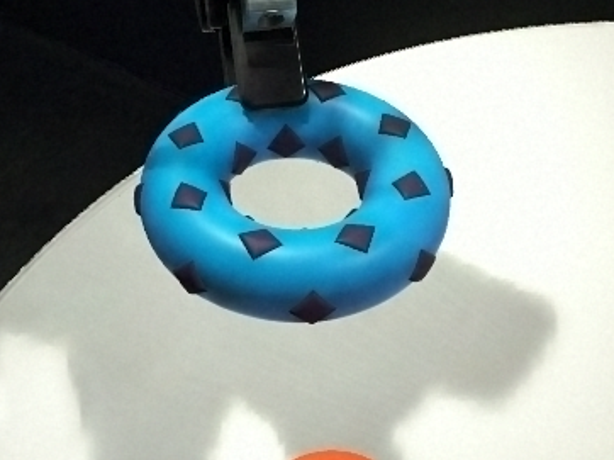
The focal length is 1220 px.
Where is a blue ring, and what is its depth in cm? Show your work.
Position in the image: (221, 275)
Opposite edges: (152, 145), (435, 254)
Apparent size = sqrt((435 - 152)^2 + (254 - 145)^2) = 303 px
True size: about 9.3 cm
Depth = focal length * true size / apparent size = 1220 * 9.3 / 303 = 37.4 cm
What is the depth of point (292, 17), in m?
0.388
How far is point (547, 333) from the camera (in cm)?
61.0
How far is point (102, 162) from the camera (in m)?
2.328
